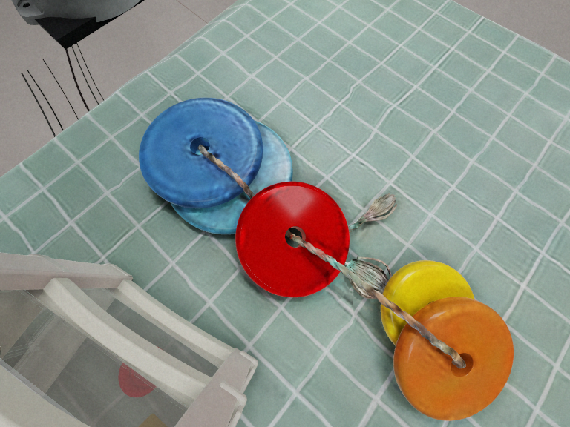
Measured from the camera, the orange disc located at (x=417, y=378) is 16 centimetres away.
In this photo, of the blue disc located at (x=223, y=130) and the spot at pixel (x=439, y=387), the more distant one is the blue disc located at (x=223, y=130).
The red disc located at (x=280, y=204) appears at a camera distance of 19 centimetres.
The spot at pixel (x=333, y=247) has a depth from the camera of 20 centimetres.
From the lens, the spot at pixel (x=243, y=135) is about 21 centimetres away.
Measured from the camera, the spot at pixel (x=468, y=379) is 16 centimetres away.
